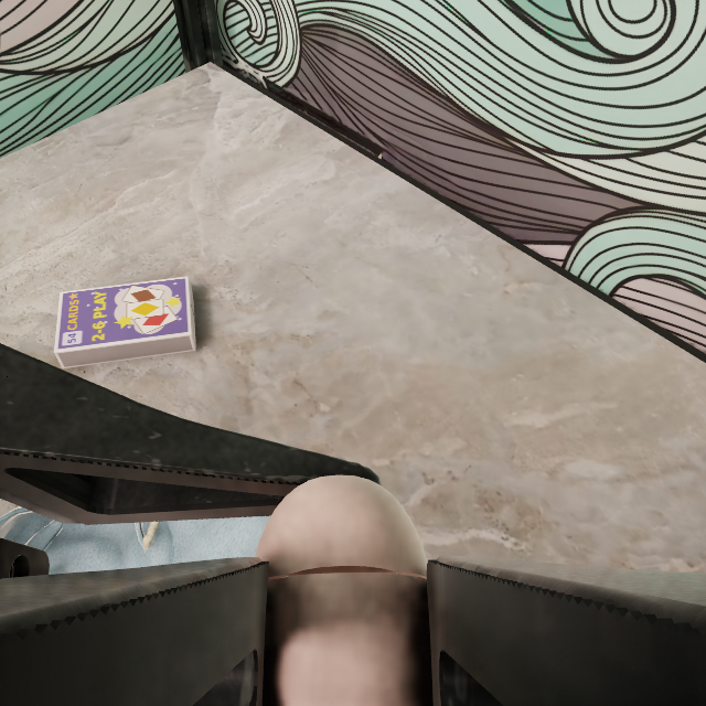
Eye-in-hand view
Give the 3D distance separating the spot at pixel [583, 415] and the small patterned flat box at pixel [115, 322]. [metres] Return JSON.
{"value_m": 0.313}

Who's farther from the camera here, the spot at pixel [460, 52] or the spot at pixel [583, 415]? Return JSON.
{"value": "spot at pixel [460, 52]"}

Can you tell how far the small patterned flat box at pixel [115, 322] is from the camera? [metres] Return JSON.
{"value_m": 0.482}

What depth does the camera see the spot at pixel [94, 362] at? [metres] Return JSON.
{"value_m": 0.480}

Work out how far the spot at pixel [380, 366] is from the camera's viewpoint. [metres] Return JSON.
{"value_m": 0.484}

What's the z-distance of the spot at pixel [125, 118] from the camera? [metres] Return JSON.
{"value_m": 0.662}

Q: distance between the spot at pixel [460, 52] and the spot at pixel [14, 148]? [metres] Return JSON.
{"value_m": 0.430}

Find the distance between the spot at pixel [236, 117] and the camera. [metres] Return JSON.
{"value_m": 0.665}

